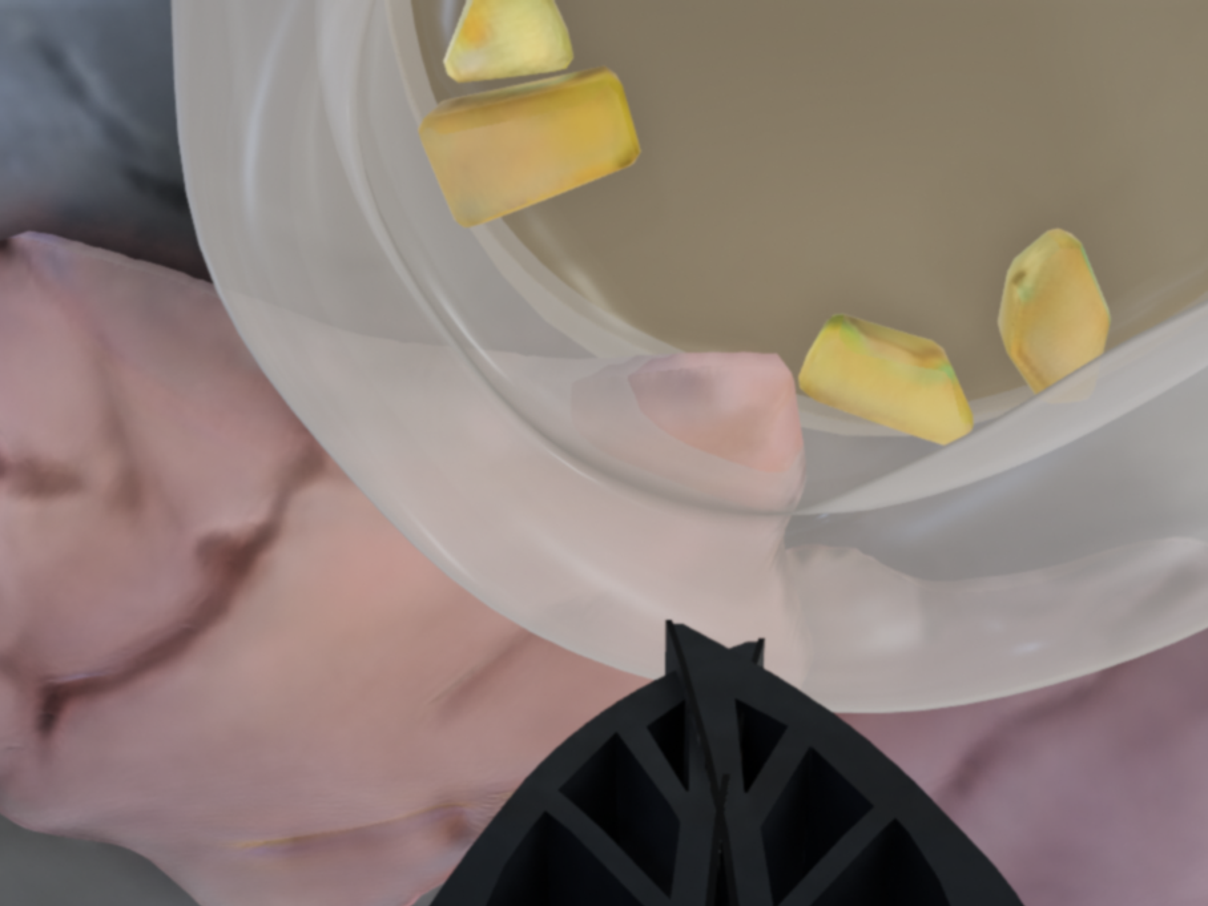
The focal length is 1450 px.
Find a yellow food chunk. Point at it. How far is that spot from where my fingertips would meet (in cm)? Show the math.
Where the fingertips would meet: at (711, 680), depth ~ 15.5 cm
Yellow food chunk: at (1043, 282), depth ~ 20.8 cm
Forward = object depth - fingertip depth = 20.8 - 15.5 = 5.3 cm
Right of the fingertips ~ 4.9 cm
Down from the fingertips ~ -5.1 cm
Straight-line distance = sqrt(forward**2 + right**2 + down**2) = sqrt(5.3**2 + 4.9**2 + (-5.1)**2) = 8.8 cm
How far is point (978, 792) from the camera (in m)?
0.233
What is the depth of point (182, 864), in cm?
25.6
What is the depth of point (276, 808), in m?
0.226
